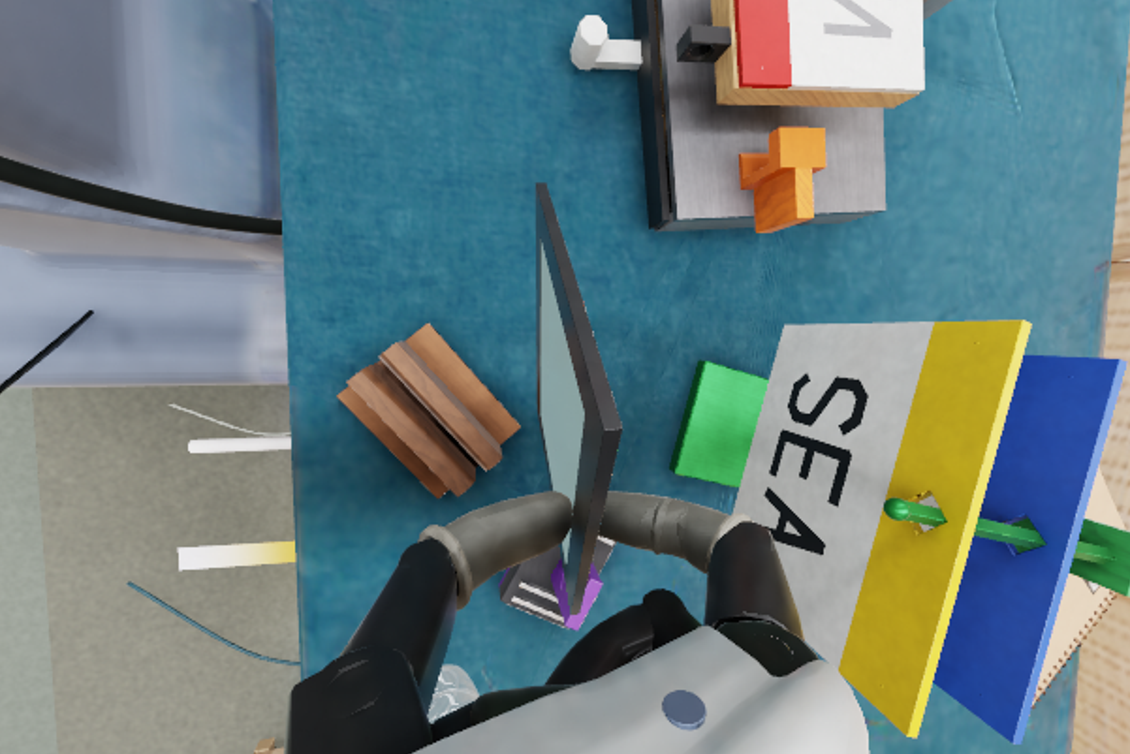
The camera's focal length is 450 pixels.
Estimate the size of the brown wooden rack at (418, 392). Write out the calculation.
Physical size ≈ 9.3 cm
Edges: (380, 355), (478, 465)
Size in the image = √((478 - 380)² + (465 - 355)²) = 147 px
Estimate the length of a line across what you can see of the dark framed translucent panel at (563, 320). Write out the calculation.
Physical size ≈ 11.5 cm
Edges: (541, 182), (597, 532)
Size in the image = √((597 - 541)² + (532 - 182)²) = 354 px
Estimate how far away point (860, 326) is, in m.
0.192
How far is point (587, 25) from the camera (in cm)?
26.2
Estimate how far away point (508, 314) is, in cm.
29.5
